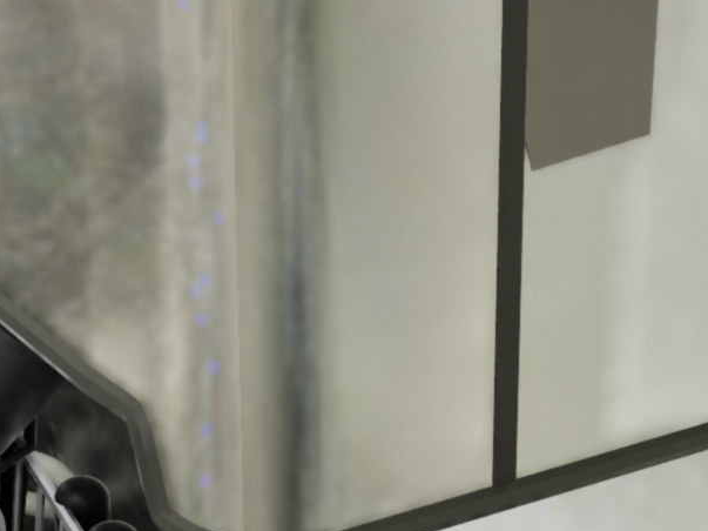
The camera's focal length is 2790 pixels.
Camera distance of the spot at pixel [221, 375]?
781 millimetres
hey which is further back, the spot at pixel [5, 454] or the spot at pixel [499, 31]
the spot at pixel [5, 454]
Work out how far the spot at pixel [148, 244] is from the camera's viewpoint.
785 millimetres
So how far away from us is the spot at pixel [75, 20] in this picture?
782 millimetres
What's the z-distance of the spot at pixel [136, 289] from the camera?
797 millimetres
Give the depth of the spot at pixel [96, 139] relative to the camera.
791 millimetres
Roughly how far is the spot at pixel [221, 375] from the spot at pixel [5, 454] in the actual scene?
502 millimetres
